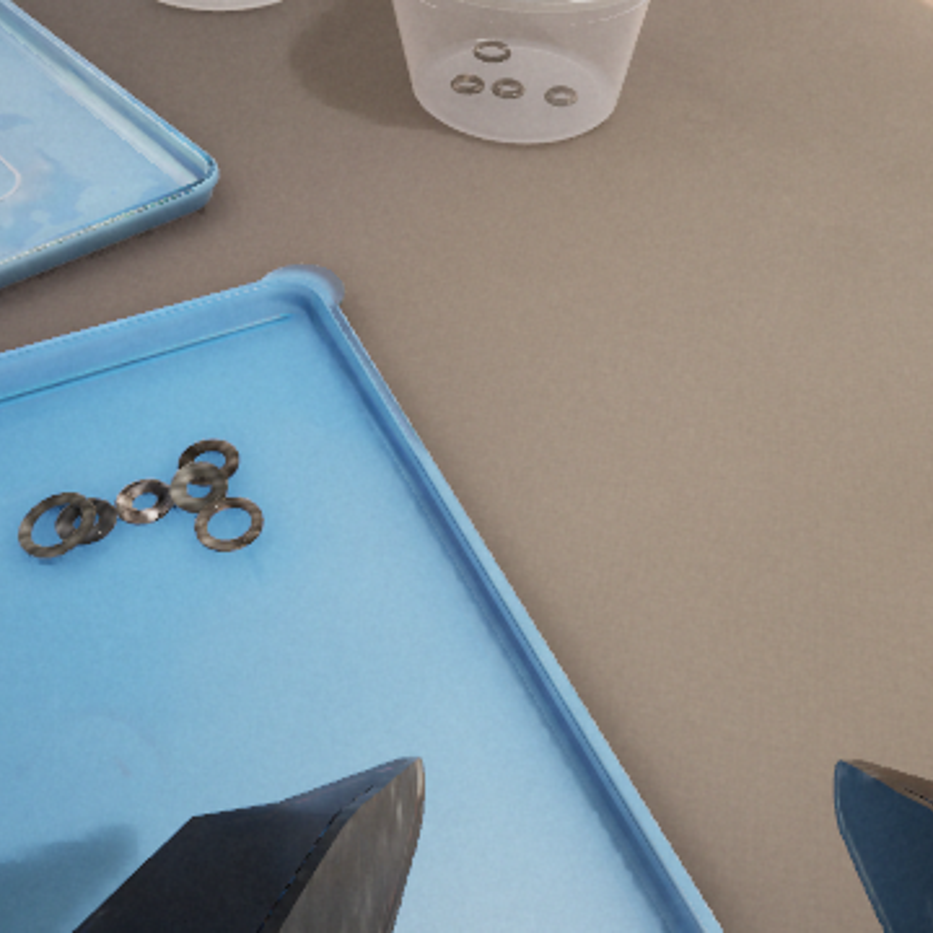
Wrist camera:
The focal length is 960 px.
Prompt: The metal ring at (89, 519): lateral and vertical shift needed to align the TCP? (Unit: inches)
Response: left by 5.2 / up by 0.7

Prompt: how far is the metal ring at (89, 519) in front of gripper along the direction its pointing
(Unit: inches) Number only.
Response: 5.3

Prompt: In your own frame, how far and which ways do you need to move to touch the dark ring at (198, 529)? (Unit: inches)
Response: left by 4.2 / up by 0.6 / forward by 5.5

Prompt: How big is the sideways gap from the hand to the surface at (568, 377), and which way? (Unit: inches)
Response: left by 0.4

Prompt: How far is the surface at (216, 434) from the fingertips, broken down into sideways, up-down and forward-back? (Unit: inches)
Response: left by 4.4 / up by 1.6 / forward by 6.5

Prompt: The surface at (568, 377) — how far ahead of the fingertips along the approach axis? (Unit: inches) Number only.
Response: 7.8

